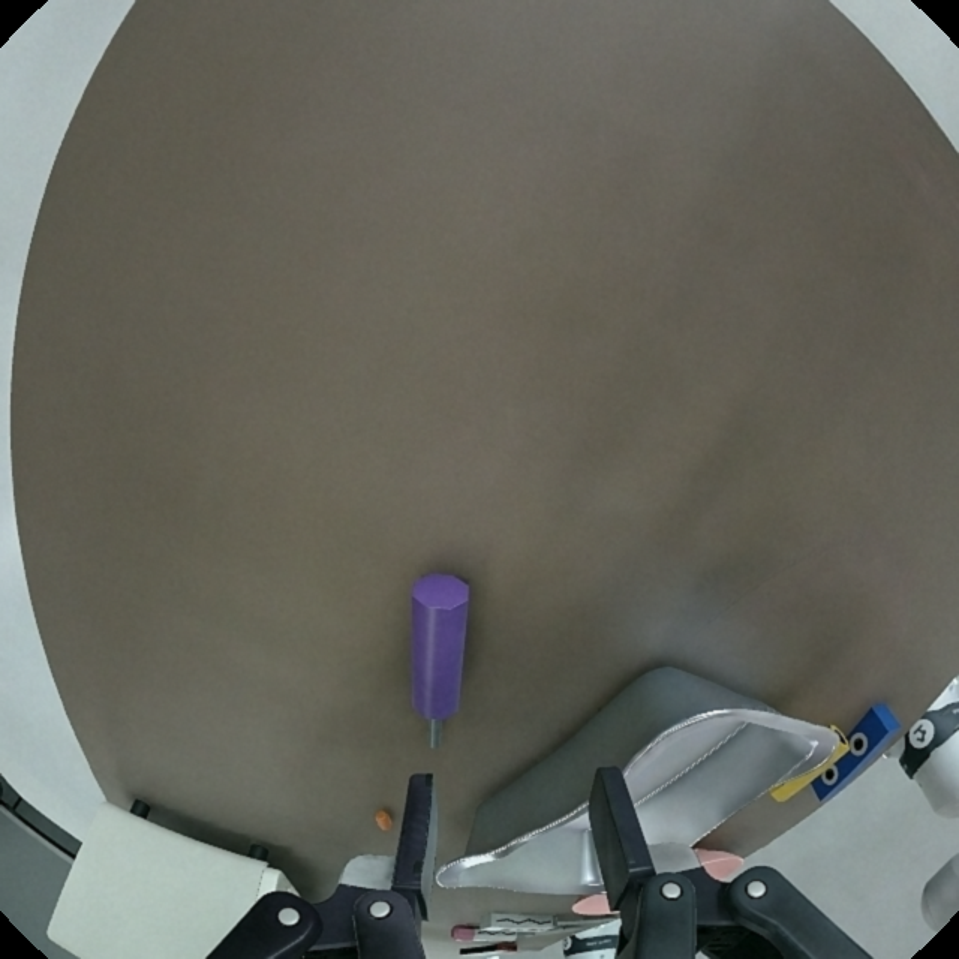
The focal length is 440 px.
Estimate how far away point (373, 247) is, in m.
0.12
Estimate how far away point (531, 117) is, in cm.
10.4
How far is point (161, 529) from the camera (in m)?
0.16
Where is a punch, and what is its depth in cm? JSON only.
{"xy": [435, 685], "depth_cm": 16.1}
